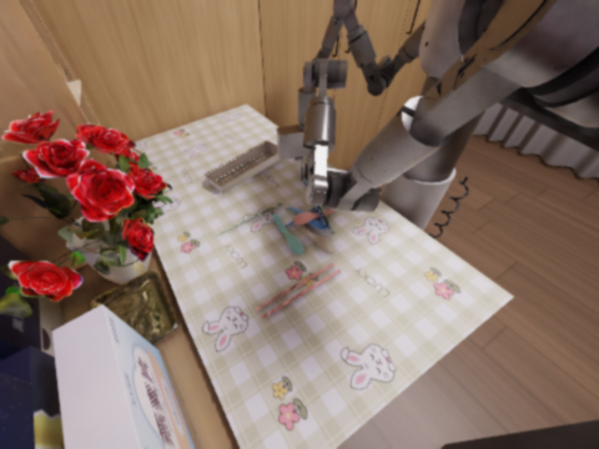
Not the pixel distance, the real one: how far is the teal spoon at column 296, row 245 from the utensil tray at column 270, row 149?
0.466 metres
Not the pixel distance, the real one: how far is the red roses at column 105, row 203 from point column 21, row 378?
0.298 metres
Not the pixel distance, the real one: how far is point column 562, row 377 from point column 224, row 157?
1.659 metres
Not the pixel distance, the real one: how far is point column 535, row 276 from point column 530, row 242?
0.248 metres
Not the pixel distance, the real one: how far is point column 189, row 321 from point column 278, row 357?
0.214 metres
